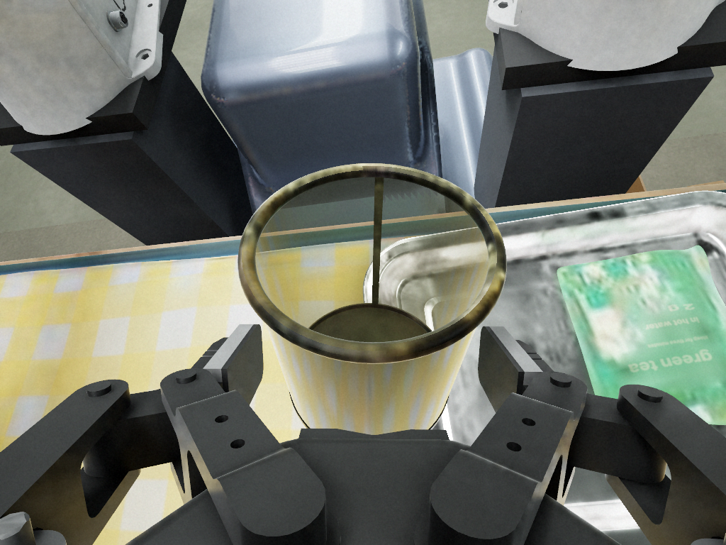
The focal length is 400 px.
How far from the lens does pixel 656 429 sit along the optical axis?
0.083 m

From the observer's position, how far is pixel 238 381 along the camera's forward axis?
4.71 inches

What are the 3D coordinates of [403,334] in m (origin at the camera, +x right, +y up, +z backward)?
(0.022, -0.034, -0.220)

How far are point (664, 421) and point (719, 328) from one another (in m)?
0.203

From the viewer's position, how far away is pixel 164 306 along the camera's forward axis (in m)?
0.306

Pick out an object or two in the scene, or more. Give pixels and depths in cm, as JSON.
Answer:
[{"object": "black mesh pen holder", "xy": [403, 299], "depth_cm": 21.8}]

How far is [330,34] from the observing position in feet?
1.148

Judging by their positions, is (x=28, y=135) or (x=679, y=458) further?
(x=28, y=135)

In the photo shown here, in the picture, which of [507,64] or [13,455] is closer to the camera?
[13,455]

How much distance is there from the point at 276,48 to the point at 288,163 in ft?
0.406

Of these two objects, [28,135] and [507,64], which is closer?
[507,64]

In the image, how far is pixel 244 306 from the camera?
294 mm

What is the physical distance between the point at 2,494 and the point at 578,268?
0.916 ft

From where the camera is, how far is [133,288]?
12.48 inches

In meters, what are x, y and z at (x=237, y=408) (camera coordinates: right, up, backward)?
(-0.025, -0.027, -0.080)

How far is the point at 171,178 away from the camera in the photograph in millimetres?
445

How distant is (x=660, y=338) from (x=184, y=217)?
51.1 cm

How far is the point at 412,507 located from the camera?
0.211 ft
